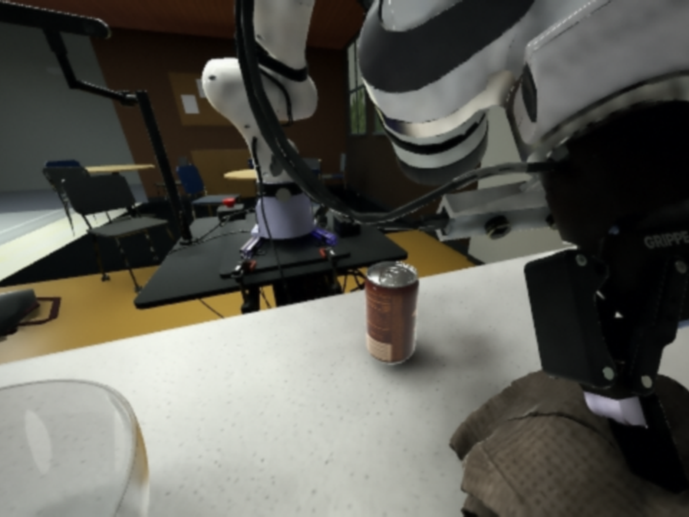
Query: How big is the soda can along its longest side?
Result: 11.2 cm
Query: Can I get the width of the soda can?
Result: 5.3 cm
